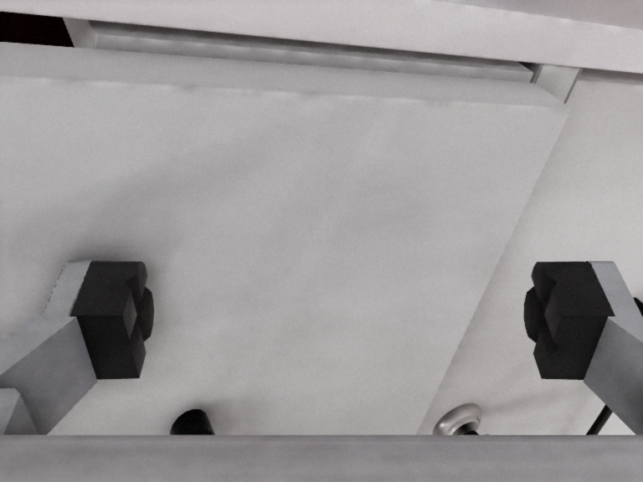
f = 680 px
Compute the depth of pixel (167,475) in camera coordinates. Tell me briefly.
Around 3.4 inches.
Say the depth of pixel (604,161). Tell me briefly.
Close to 8.6 inches.
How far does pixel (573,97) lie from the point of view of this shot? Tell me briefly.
I'd estimate 7.7 inches.
